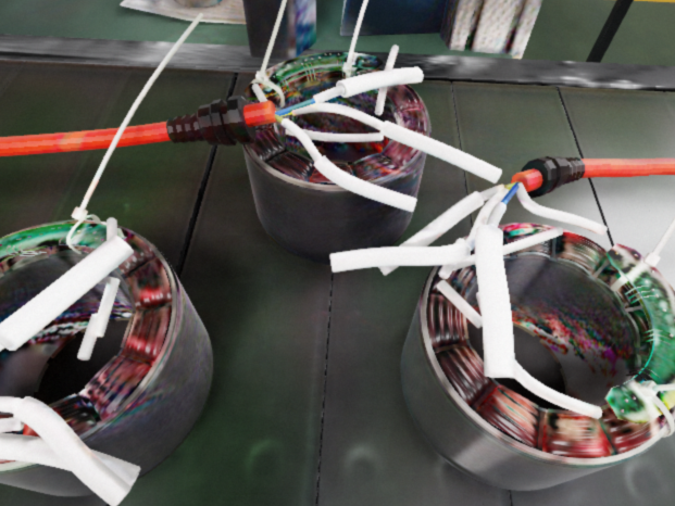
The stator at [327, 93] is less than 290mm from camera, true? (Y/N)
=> Y
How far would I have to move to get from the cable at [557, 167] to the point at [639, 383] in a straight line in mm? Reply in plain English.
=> The cable at [557, 167] and the point at [639, 383] are 102mm apart.
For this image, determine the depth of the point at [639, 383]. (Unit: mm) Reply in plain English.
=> From where the picture was taken, the point at [639, 383] is about 176mm away.
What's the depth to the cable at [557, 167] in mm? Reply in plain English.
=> Seen from the camera, the cable at [557, 167] lies at a depth of 216mm.
